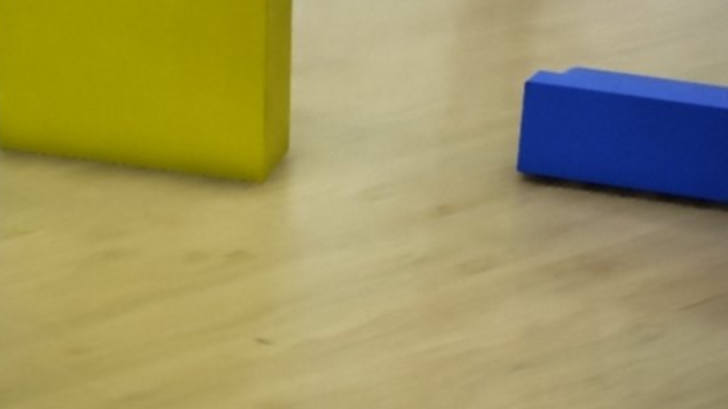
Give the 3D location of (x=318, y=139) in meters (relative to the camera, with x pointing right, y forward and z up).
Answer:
(-0.016, 1.031, 0.022)

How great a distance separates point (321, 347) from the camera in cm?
88.7

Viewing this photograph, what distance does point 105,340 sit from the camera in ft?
2.91

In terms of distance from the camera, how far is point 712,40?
1.13m

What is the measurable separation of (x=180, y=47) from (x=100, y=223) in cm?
6.6

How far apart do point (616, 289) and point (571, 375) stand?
6.1 cm

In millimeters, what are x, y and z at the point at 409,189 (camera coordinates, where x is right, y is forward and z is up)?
(15, 994, 5)

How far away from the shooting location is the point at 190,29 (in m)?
0.98

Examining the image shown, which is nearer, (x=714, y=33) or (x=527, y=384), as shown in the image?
(x=527, y=384)

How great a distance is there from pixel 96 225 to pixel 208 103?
60 millimetres

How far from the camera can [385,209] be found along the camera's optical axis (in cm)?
97.9

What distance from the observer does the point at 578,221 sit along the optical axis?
0.97 metres

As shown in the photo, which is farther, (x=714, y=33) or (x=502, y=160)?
(x=714, y=33)

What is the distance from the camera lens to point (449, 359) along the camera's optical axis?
88.2cm

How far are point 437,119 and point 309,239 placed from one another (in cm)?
11.2

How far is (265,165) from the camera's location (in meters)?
0.99
